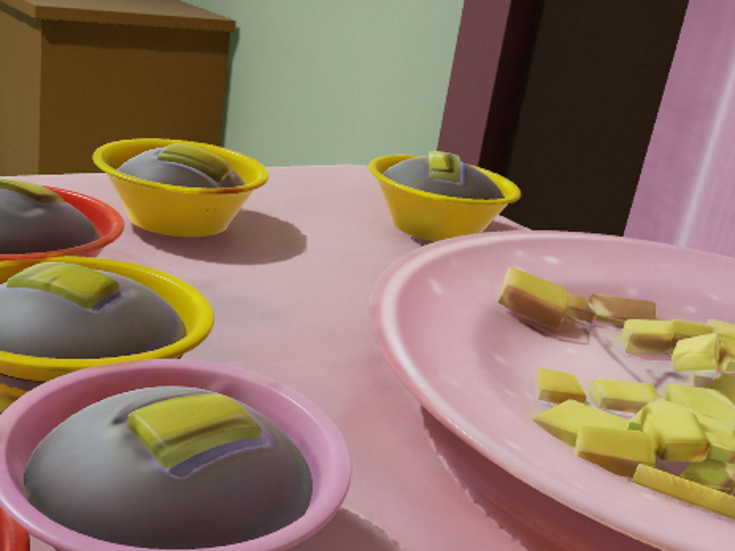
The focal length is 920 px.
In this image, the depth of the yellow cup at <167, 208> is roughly 15 inches.
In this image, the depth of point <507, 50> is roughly 52 inches.
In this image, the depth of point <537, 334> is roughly 13 inches.
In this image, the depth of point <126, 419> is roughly 8 inches.
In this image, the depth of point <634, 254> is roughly 16 inches.
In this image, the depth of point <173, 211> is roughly 15 inches.
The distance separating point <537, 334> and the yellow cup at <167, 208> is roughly 6 inches.
